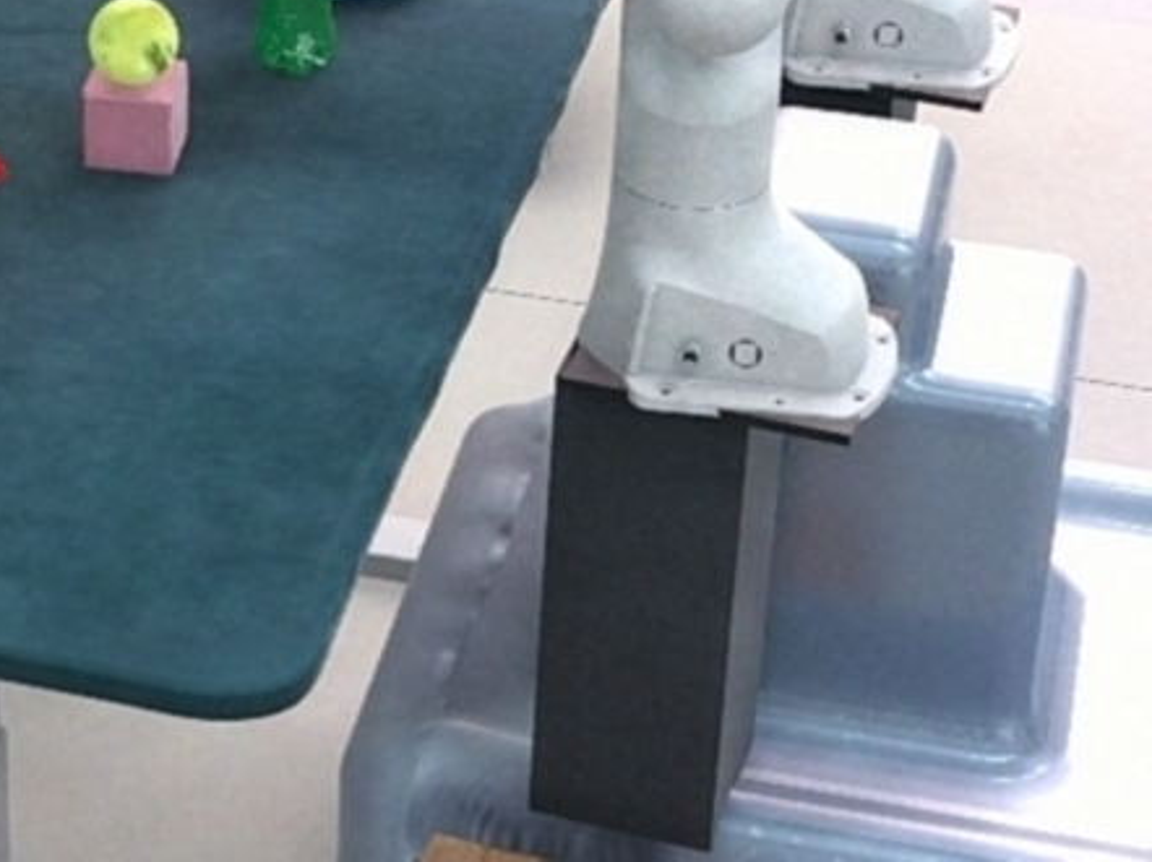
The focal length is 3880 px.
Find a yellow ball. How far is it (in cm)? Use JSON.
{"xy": [139, 50], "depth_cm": 291.3}
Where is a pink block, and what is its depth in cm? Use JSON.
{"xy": [142, 144], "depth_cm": 295.6}
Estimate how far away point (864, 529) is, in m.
2.927
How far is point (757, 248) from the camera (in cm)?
266.8
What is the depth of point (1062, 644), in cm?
310.0
